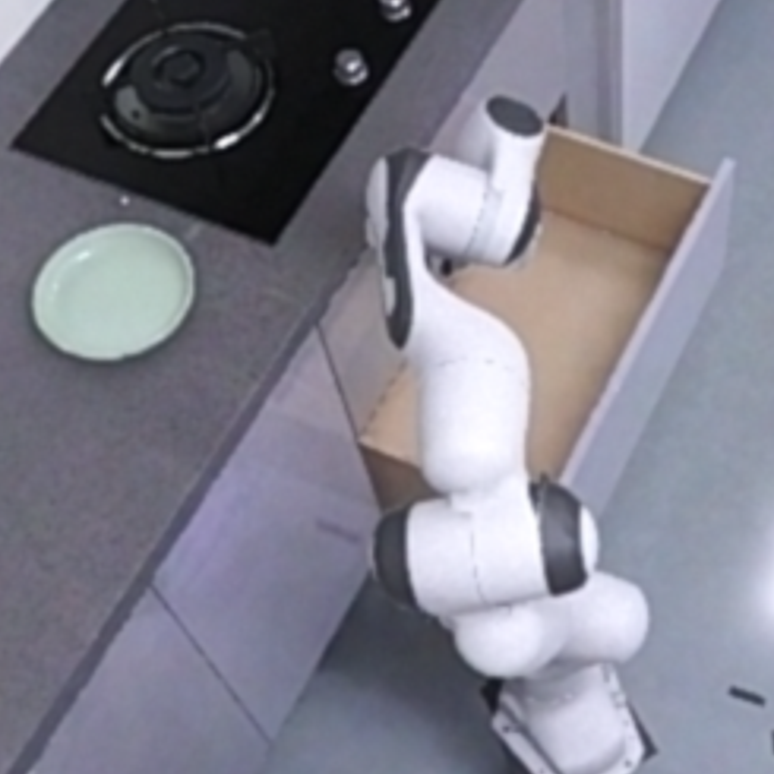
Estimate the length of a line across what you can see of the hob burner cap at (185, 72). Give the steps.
Actual size: about 13.1 cm
Opposite edges: (132, 91), (227, 59)
Apparent size = sqrt((227 - 132)^2 + (91 - 59)^2) = 100 px
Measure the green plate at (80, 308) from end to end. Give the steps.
Actual size: about 19.5 cm
Opposite edges: (34, 292), (191, 292)
Apparent size = 191 - 34 = 157 px
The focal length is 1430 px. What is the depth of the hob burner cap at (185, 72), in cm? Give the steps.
Distance = focal length * actual size / apparent size = 1430 * 13.1 / 100 = 187.3 cm
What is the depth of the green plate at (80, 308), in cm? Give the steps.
Distance = focal length * actual size / apparent size = 1430 * 19.5 / 157 = 177.6 cm
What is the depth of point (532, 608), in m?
1.415
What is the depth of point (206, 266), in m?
1.823
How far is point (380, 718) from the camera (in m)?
2.420
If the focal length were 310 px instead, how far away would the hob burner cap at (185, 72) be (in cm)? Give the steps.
Distance = focal length * actual size / apparent size = 310 * 13.1 / 100 = 40.6 cm
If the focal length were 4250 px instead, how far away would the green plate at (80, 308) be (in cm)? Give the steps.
Distance = focal length * actual size / apparent size = 4250 * 19.5 / 157 = 527.9 cm
